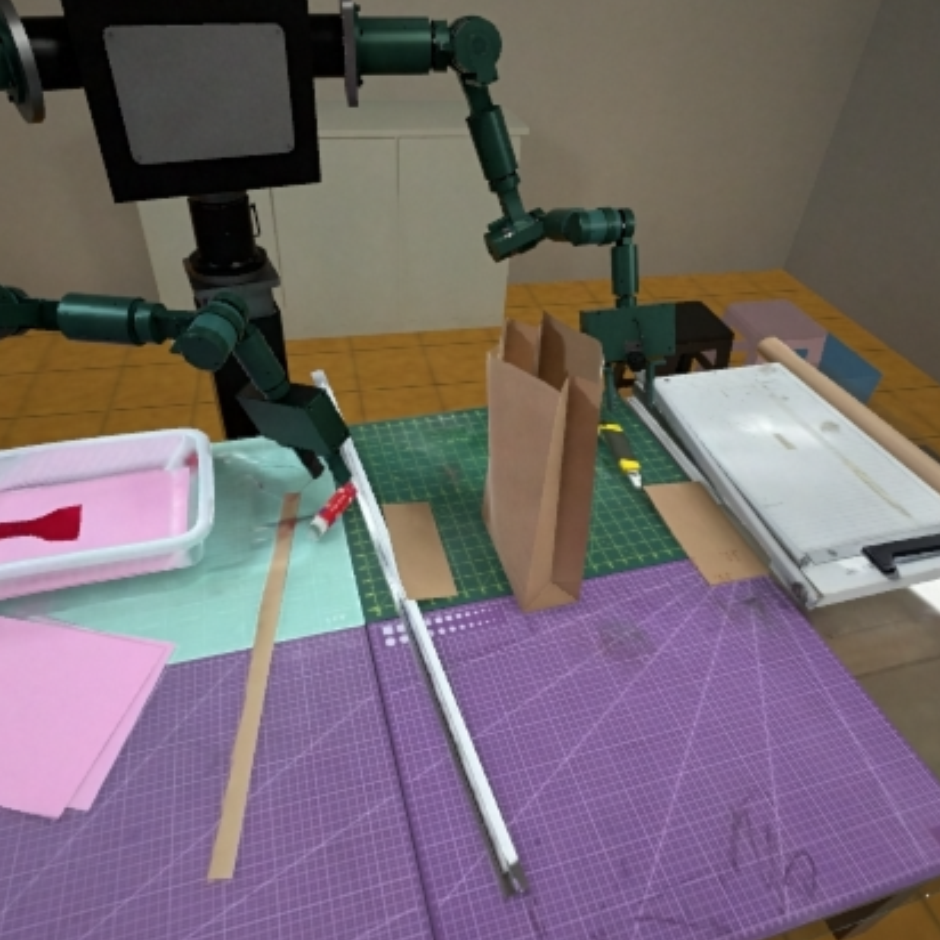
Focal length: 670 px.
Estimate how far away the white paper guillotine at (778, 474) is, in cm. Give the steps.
Real size: about 56.0 cm
Edges: (659, 376), (912, 584)
Size in pixels = sqrt((912 - 659)^2 + (584 - 376)^2) = 328 px
Distance from the camera = focal length * real size / size in pixels = 670 * 56.0 / 328 = 114.4 cm
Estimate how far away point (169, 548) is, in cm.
91.5
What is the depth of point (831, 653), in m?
0.907
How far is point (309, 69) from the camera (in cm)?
101.8
